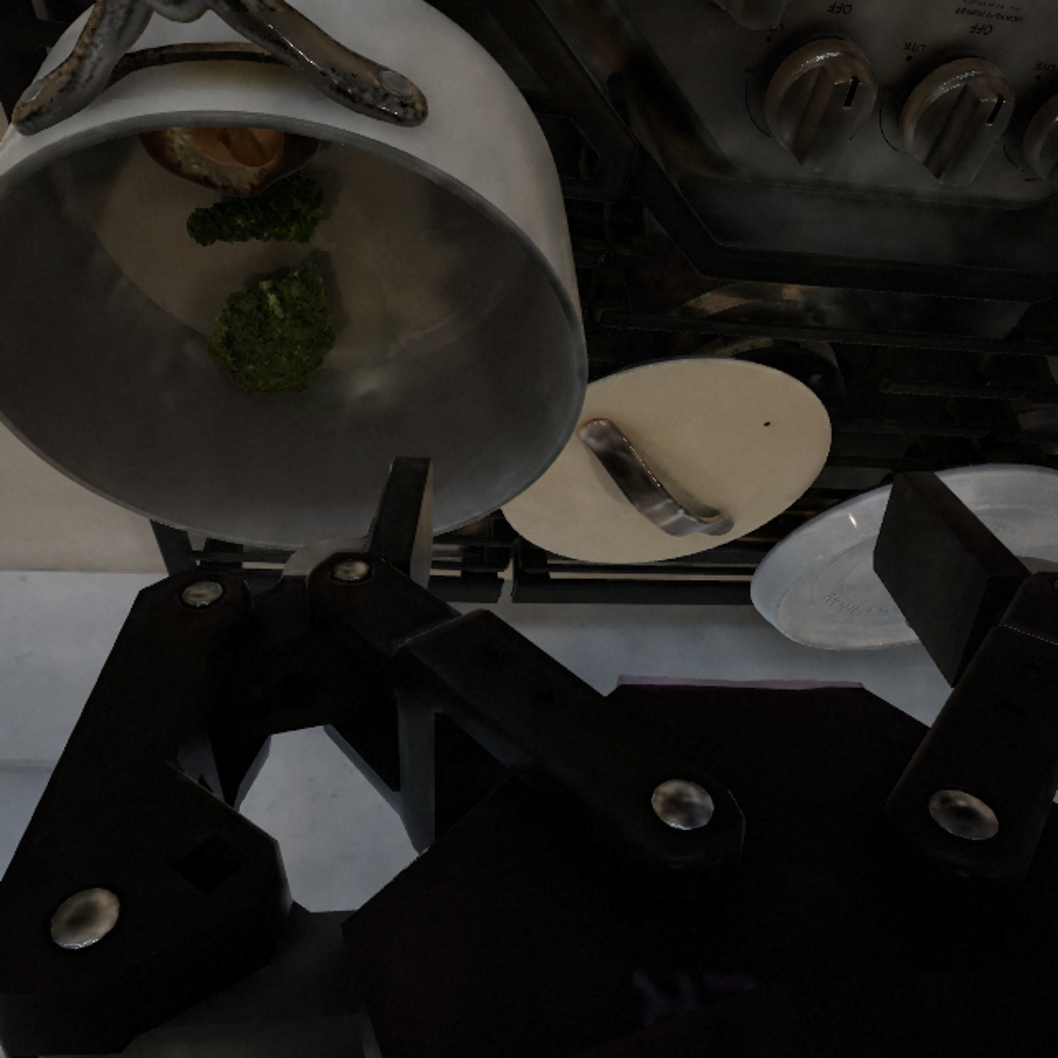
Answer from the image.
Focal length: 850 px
What does the stove knob at column 979, row 108 measure across in m? Number only.
0.040

Of the two, the broccoli sprig at column 280, row 212 and the cream pot lid at column 648, row 473, which one is farther back?
cream pot lid

Let's figure out how wide the food at column 266, row 354 is. (Unit: m) Number only.
0.054

